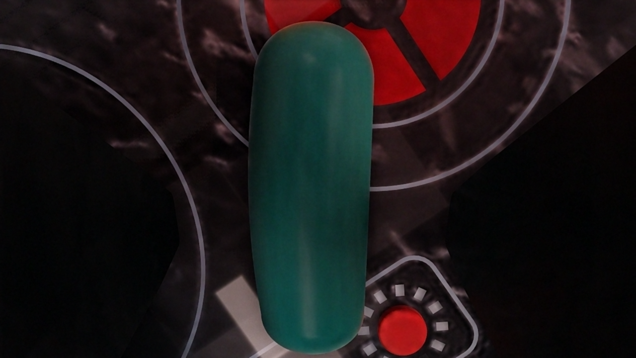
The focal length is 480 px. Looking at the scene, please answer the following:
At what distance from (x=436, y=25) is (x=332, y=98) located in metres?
0.040

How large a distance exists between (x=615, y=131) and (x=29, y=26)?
0.405 feet

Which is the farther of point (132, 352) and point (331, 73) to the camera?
point (132, 352)

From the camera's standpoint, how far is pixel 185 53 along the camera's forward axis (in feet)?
0.374

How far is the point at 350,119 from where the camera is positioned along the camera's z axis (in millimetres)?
91

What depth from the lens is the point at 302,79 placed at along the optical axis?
3.49 inches

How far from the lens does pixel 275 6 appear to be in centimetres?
11.3

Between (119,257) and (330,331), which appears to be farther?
(330,331)

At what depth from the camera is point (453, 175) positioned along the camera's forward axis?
0.115 metres

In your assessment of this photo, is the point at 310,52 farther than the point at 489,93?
No

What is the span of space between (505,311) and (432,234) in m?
0.048

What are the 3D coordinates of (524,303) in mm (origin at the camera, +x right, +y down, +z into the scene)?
(27, 16, 63)

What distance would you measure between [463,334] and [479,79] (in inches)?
2.45

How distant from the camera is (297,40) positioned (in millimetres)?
90

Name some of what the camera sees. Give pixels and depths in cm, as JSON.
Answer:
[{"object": "green cucumber", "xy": [311, 133], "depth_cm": 8.9}]

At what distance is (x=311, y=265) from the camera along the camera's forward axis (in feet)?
0.303

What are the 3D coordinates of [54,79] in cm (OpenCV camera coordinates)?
(-6.3, -2.4, 11.5)

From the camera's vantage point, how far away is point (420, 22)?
11.2cm
